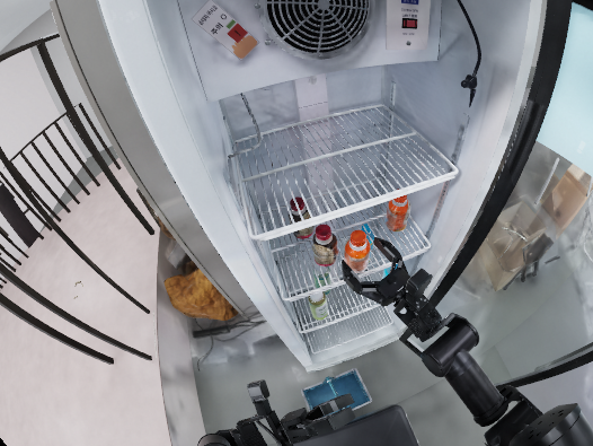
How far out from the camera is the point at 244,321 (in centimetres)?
153.8

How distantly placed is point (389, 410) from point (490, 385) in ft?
2.341

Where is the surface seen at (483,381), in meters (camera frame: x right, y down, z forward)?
(0.376, 0.331, 0.373)

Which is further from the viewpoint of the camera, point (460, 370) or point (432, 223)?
point (432, 223)

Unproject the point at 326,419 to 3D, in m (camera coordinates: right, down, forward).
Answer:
(0.049, 0.343, 0.367)

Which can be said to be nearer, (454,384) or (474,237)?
(454,384)

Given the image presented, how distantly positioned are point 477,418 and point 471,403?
4.7 centimetres

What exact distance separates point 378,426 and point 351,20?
1.338 m

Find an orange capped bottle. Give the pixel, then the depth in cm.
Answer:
(396, 209), 67.1 cm

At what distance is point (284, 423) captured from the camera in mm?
405

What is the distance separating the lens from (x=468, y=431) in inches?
34.58

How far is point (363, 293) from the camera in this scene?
0.558 metres

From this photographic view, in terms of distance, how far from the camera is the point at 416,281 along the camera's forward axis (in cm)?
43.7

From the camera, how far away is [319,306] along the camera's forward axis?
0.781 metres

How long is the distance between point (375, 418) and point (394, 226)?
855 millimetres

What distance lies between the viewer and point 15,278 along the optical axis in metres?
0.441

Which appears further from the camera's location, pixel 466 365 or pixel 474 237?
pixel 474 237

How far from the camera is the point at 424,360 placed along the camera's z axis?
0.469m
